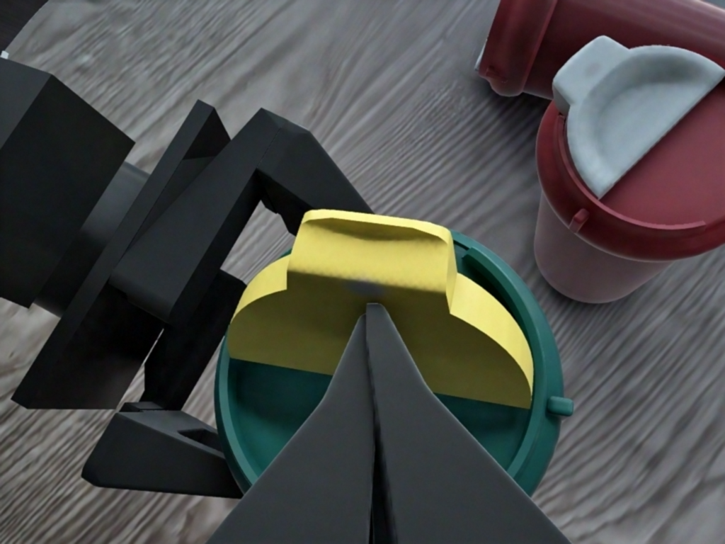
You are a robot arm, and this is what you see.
Measured from the camera, point <474, 110> is 41 cm away.
The red cup at pixel <626, 166> sits 24 cm from the camera.
The distance from the camera to point <495, 137> is 40 cm.
Of point <460, 368> and point <610, 429>, the camera is farther from point <610, 429>.
In this image, the depth of point <668, 132> is roughly 25 cm.
The camera sees point <706, 382> at a depth of 35 cm.
